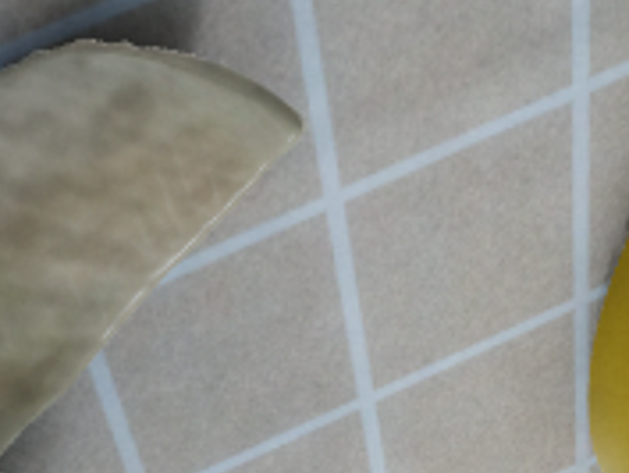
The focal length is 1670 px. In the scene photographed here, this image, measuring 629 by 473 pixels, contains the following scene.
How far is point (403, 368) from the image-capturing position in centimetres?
26.8

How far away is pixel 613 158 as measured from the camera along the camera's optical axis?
0.257 m

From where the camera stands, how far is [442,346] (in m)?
0.269

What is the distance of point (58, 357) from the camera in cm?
19.4

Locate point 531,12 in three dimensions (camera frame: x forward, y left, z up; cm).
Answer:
(22.8, -2.9, 3.0)

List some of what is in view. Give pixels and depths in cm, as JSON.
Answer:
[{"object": "beige dumpling", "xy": [15, 222], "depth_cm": 19.0}]

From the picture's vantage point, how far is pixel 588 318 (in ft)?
0.927

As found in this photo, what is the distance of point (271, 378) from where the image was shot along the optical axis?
25.5cm

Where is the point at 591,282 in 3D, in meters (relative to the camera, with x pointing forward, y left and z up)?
(0.276, -0.044, -0.007)

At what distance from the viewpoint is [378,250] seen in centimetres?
24.6

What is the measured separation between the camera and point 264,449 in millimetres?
266
